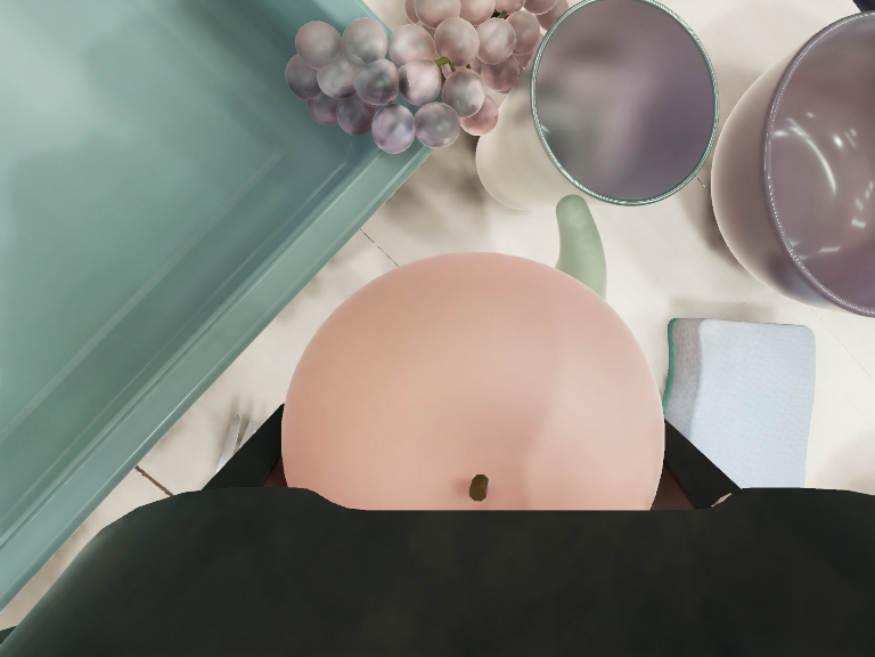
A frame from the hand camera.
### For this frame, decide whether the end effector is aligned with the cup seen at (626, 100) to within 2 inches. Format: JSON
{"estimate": false}

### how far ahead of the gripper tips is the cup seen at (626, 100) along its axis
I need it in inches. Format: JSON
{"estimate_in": 7.3}

